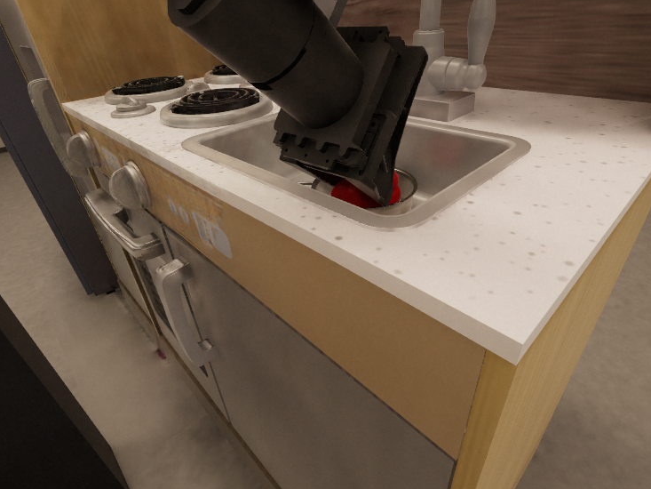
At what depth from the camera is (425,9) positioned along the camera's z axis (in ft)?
1.11

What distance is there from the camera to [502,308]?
142 millimetres

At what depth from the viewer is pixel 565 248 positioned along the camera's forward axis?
17.2 cm

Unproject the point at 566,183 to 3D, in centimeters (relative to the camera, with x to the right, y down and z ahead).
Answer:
(15.0, -3.8, 22.7)

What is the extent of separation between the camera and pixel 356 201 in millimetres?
300

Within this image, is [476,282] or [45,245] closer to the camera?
[476,282]

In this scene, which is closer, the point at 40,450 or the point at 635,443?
the point at 40,450

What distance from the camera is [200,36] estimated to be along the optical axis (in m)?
0.17

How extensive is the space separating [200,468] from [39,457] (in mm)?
283

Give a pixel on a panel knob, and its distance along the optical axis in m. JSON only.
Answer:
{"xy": [128, 180], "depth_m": 0.410}

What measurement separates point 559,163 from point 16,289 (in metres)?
1.52

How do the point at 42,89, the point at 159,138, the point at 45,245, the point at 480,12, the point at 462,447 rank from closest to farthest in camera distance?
the point at 462,447 < the point at 480,12 < the point at 159,138 < the point at 42,89 < the point at 45,245

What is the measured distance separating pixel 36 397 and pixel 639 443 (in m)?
0.99

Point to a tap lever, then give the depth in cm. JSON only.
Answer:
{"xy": [478, 50], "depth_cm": 32.2}

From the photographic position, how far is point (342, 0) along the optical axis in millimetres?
221

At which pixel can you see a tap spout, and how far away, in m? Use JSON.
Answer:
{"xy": [428, 5], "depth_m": 0.335}

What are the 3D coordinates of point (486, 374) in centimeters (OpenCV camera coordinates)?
(6.6, 5.3, 15.0)

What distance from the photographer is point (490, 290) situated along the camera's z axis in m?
0.15

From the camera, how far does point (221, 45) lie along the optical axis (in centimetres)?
17.5

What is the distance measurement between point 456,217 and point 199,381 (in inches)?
26.10

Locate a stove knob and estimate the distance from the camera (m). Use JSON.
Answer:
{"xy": [128, 103], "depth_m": 0.457}
